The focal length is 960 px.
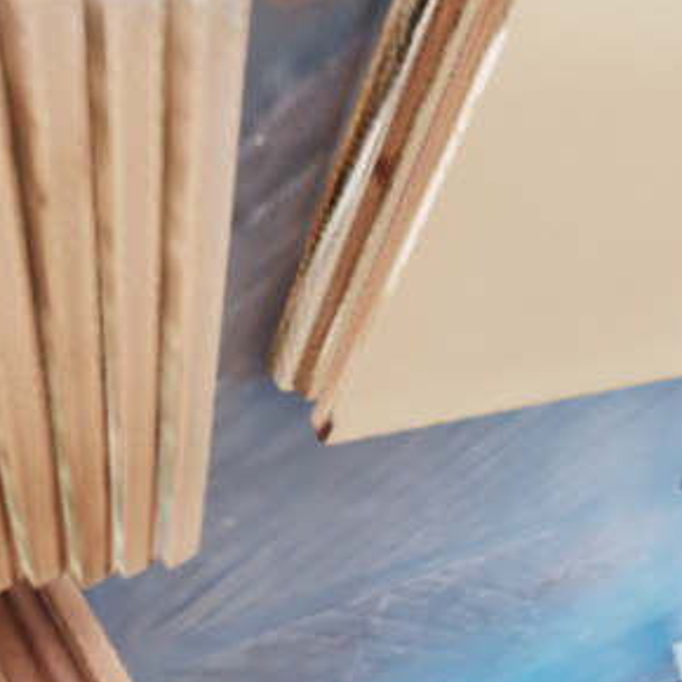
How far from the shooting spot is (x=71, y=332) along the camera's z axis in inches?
4.59

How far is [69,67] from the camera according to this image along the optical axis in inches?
3.62

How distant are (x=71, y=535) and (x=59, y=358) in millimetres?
45

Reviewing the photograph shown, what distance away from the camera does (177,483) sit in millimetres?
149

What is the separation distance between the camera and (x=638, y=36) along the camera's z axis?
0.528ft

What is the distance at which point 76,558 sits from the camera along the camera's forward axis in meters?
0.156

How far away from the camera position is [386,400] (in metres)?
0.215

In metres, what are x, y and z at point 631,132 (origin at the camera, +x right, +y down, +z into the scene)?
(0.052, -0.037, 0.179)

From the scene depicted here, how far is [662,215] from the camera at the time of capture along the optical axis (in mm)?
205

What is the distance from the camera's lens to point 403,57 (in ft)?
0.529

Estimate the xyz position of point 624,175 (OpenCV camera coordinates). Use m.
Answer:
(0.054, -0.031, 0.188)

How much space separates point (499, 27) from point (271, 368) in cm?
9.5

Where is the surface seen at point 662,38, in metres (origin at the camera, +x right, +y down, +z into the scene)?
(0.052, -0.049, 0.164)

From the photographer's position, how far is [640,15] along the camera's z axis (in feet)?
0.517

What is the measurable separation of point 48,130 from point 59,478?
6.3 centimetres

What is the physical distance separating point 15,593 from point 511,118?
0.158 metres

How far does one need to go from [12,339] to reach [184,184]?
1.12 inches
